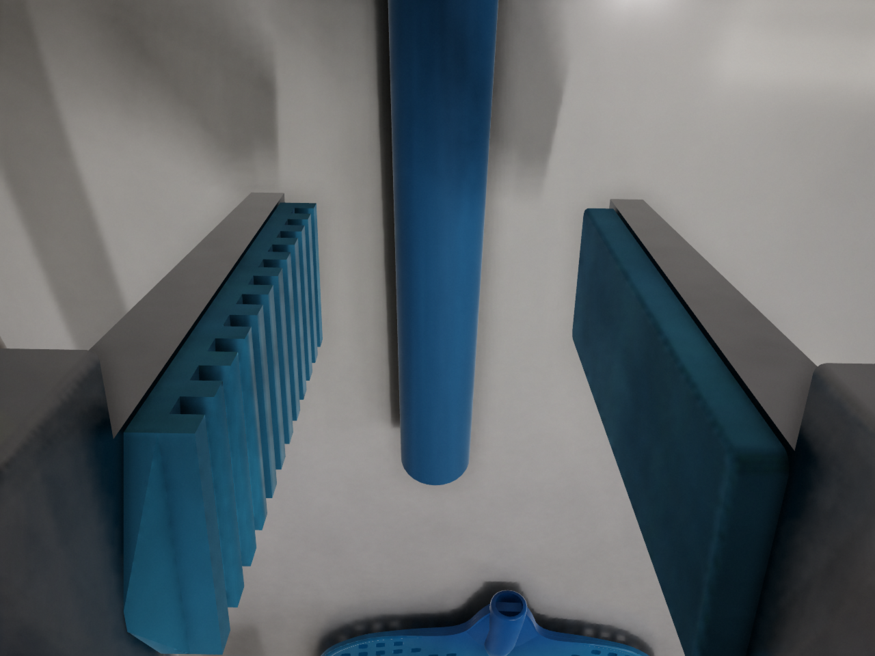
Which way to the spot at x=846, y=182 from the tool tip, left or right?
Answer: right
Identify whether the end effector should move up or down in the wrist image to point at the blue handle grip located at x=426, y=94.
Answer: up
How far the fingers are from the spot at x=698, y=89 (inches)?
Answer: 1.7
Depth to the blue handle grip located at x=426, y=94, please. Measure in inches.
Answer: 3.6
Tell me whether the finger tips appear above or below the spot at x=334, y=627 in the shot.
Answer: above
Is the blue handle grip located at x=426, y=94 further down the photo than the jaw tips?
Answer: no
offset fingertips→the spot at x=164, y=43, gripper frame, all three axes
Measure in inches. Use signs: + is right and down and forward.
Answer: -1.4, -0.9, +0.8
